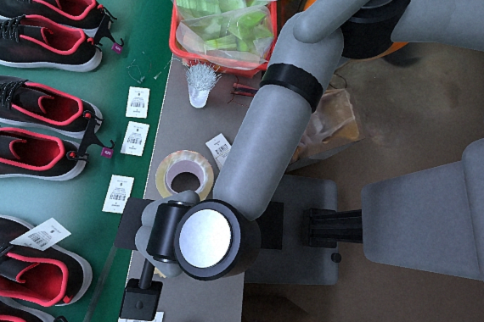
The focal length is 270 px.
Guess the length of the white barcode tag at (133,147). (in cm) 7.8 cm
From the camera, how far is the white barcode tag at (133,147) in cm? 64.5 cm
